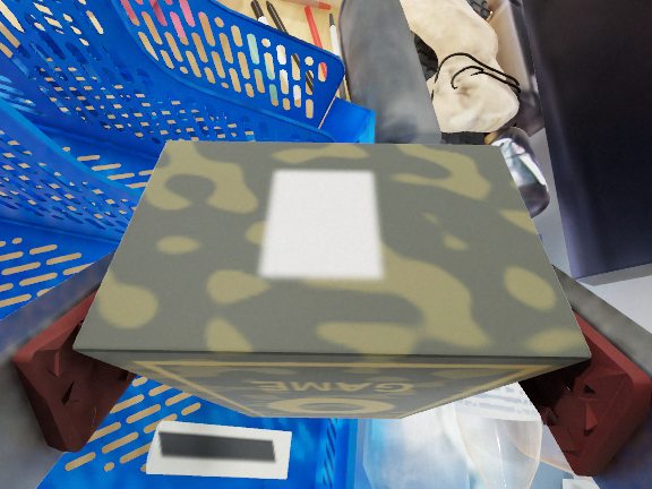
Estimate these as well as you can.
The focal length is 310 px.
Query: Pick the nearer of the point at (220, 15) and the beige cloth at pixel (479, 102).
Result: The point at (220, 15).
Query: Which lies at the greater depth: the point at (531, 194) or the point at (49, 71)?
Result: The point at (531, 194).
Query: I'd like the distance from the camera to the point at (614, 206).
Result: 252 millimetres.
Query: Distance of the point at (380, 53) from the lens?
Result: 308 millimetres.
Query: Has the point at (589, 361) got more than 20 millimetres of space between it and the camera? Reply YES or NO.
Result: YES.
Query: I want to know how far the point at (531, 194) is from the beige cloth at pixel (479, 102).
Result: 119 millimetres.
